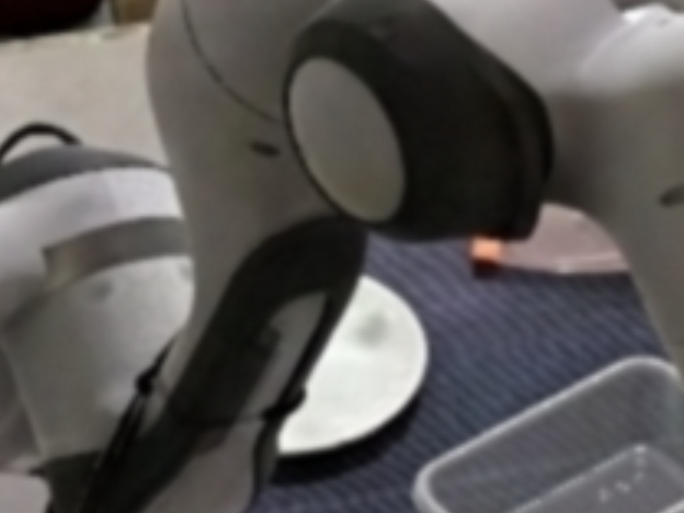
1. How far off is the spot at pixel (415, 215) from whoever took this picture?
Options: 2.5 metres | 3.8 metres
2.5 metres
2. Tell me the distance from the camera to the spot at pixel (458, 146).
Options: 4.3 metres | 2.4 metres
2.4 metres
3. How far does the spot at pixel (580, 106) lie from the point of view of this shot?
Options: 0.6 metres | 2.4 metres | 1.2 metres
2.4 metres
4. Camera distance of the spot at pixel (383, 501)?
Options: 7.2 metres | 3.1 metres | 4.8 metres
3.1 metres
5. depth of the spot at pixel (162, 462)
Options: 3.9 metres | 5.5 metres | 2.8 metres
2.8 metres
6. what depth is the spot at pixel (212, 254) at
Options: 1.5 metres | 2.7 metres
2.7 metres
